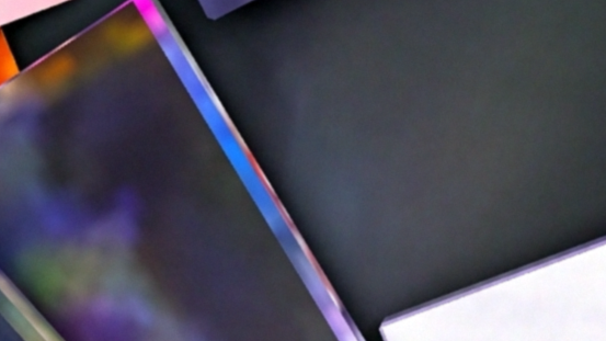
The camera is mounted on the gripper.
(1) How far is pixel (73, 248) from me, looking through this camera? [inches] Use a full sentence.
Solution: Pixel (73, 248) is at a depth of 4.3 in.
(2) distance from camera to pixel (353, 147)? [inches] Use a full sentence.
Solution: The range from the camera to pixel (353, 147) is 4.2 in.
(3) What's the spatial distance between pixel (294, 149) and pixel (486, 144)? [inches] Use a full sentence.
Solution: The estimated distance from pixel (486, 144) to pixel (294, 149) is 0.7 in.
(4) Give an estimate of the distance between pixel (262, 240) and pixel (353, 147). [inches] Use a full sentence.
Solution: As the crow flies, pixel (262, 240) to pixel (353, 147) is 0.4 in.
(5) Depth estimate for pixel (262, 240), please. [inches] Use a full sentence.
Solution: Pixel (262, 240) is at a depth of 4.1 in.
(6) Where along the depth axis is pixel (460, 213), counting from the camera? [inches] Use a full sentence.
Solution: The depth of pixel (460, 213) is 4.2 in.
